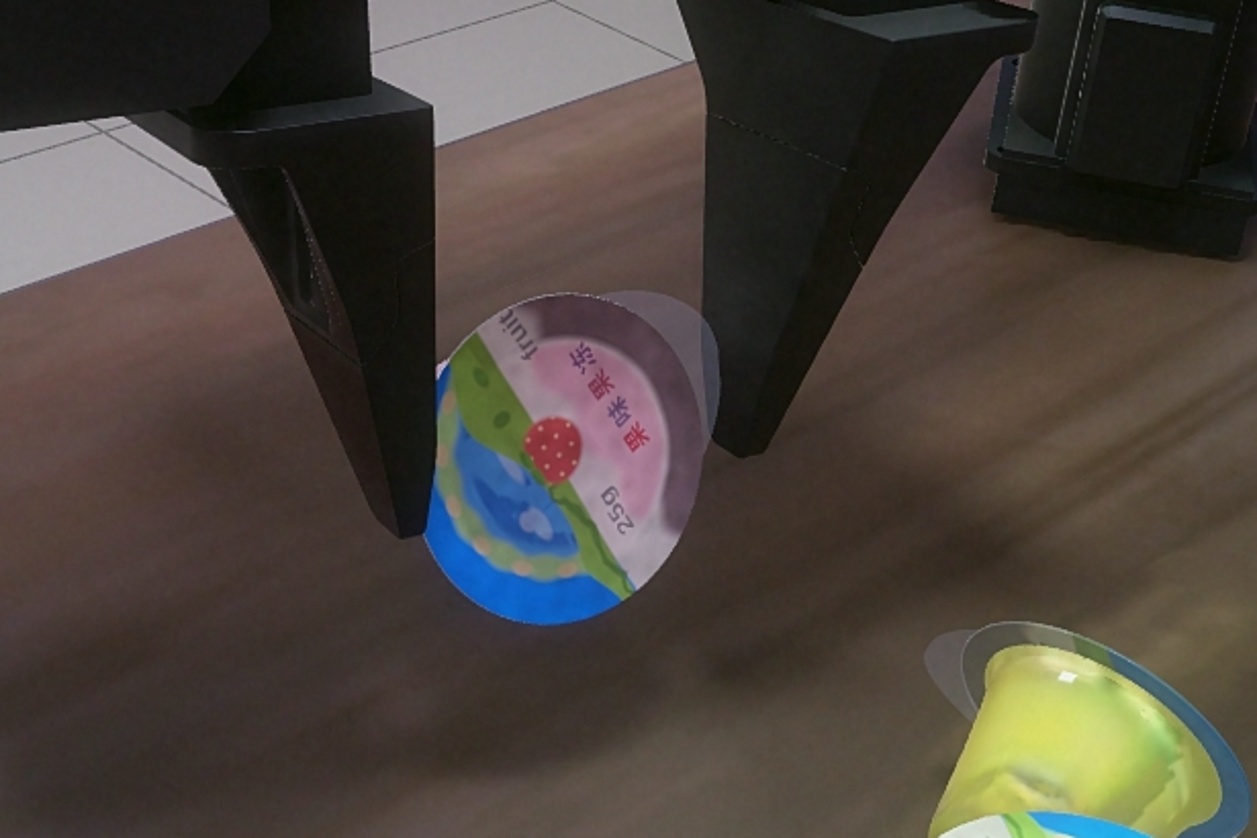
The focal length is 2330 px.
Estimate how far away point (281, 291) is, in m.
0.324
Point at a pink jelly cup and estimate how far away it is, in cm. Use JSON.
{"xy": [542, 387], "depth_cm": 34.3}
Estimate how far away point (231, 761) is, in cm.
36.5
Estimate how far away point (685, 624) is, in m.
0.407
